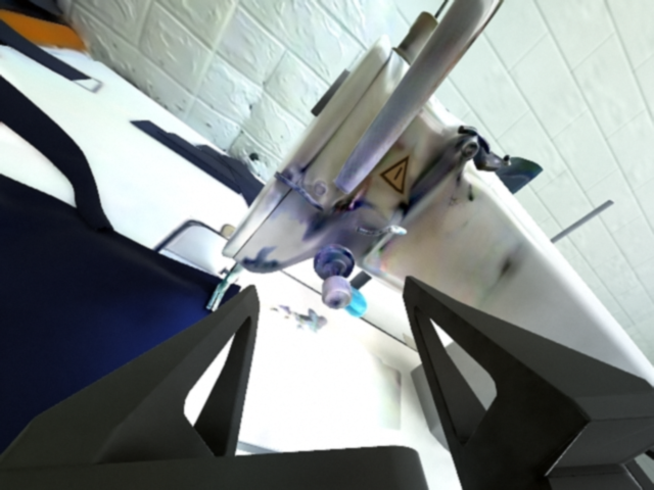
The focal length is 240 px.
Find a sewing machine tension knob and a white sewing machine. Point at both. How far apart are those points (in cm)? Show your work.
Sewing machine tension knob: at (337, 292), depth: about 11.0 cm
White sewing machine: at (374, 188), depth: about 11.6 cm
Offset in the image plane: about 5.3 cm
Depth offset = 11.6 - 11.0 = 0.6 cm
Straight-line distance = sqrt(offset in the image plane^2 + depth offset^2) = sqrt(5.3^2 + 0.6^2) = 5.3 cm
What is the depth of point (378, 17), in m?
0.37
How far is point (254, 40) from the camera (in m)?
0.38
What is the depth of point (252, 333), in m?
0.11
